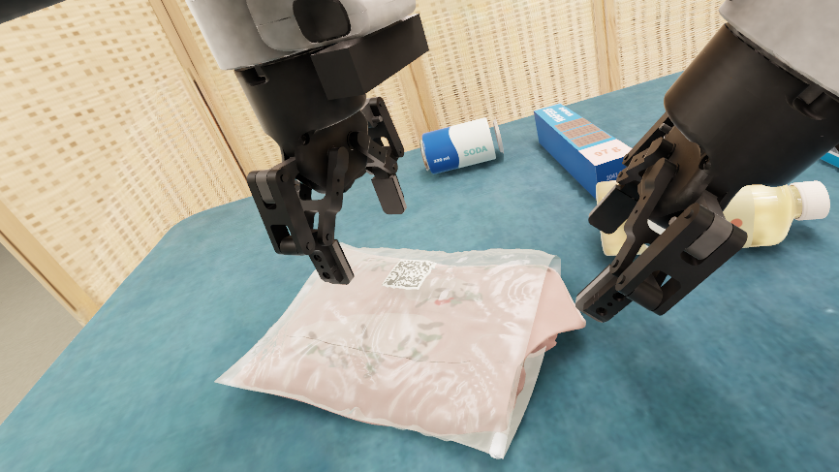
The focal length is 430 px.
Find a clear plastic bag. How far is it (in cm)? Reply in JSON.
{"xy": [468, 339], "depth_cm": 31.1}
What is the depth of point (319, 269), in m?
0.308
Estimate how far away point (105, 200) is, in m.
0.810
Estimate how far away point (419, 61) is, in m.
1.060
